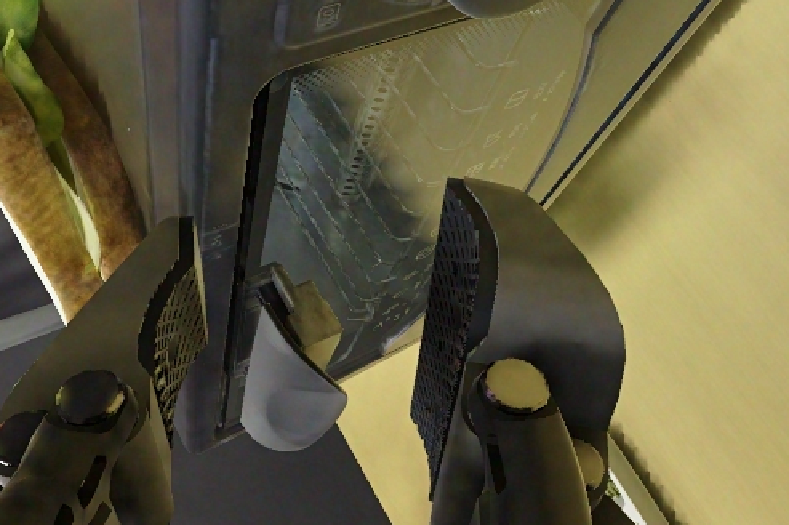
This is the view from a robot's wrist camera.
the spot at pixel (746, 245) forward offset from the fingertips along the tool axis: 0.092 m
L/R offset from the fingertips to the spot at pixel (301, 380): Left by 0.008 m
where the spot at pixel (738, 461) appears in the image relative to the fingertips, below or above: Below
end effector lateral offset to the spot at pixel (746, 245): Right by 0.155 m
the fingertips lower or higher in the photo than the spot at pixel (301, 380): Higher
